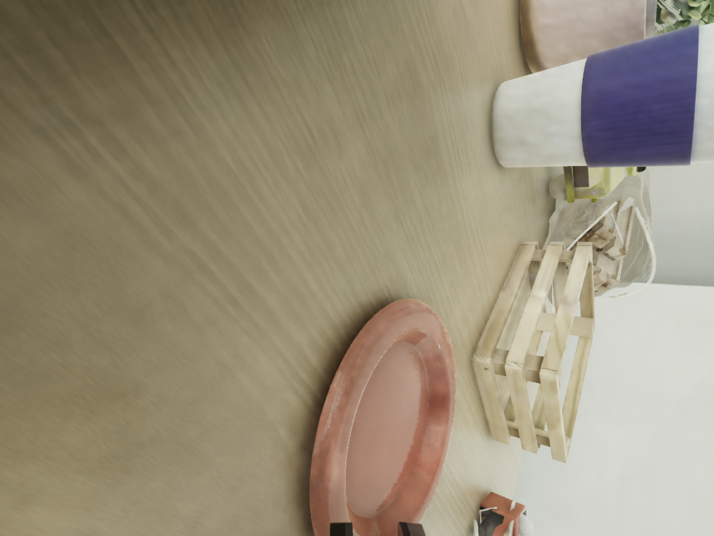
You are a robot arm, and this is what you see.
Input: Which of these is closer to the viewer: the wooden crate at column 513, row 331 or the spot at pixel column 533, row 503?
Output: wooden crate at column 513, row 331
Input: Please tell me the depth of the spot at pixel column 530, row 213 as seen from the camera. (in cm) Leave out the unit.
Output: 43.8
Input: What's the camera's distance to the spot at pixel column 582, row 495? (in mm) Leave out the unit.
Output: 497
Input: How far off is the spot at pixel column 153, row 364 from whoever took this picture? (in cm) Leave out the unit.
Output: 11.2
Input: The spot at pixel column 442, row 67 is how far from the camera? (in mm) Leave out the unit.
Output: 248
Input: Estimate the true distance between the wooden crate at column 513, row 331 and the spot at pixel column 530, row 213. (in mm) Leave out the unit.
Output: 128
